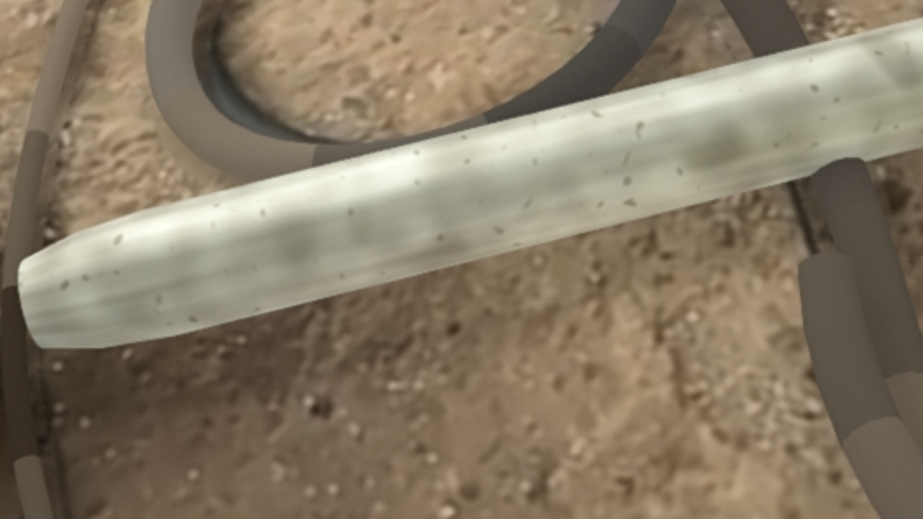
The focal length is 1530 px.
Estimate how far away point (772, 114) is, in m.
0.385
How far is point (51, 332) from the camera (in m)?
0.379
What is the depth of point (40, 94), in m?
0.440
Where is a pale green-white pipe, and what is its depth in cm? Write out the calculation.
Position in the image: (194, 257)
Edge pixels: (580, 101), (611, 224)
Size in pixels = √((611 - 580)² + (224 - 101)²) = 127 px
Actual size ≈ 3.2 cm
Distance = focal length × actual size / size in pixels = 1530 × 3.2 / 127 = 38.6 cm
